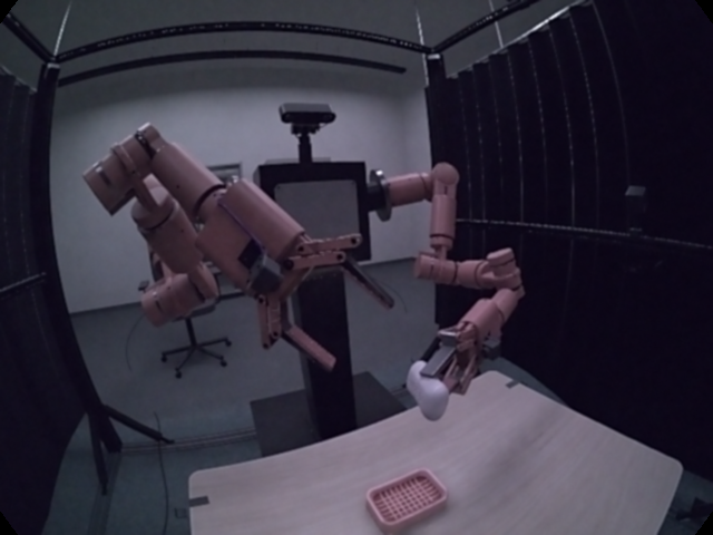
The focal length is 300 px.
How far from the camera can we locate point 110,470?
845 mm

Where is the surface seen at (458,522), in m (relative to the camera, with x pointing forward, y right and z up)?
(0.322, 0.158, -0.395)

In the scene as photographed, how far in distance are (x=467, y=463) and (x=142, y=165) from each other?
2.227ft

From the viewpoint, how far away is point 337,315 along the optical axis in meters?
0.84

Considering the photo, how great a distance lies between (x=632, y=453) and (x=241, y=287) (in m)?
0.75

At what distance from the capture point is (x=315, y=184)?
0.73 metres

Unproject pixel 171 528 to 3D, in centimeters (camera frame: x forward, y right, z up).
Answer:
(67.0, -72.1, -101.5)

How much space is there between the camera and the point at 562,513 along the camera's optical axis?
276 millimetres

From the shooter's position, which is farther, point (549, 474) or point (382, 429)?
point (382, 429)

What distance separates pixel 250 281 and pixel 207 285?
0.852 ft

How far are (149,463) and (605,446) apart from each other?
5.757 feet

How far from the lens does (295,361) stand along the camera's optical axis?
209.0 centimetres

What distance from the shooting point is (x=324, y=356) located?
0.29m

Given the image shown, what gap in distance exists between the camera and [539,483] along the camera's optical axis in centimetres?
35.3

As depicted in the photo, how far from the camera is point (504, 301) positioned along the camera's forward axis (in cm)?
50.0

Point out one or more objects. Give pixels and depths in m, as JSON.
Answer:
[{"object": "pink soap dish", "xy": [406, 496], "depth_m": 0.391}]

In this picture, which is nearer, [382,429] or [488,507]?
[488,507]

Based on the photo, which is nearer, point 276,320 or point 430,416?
point 276,320
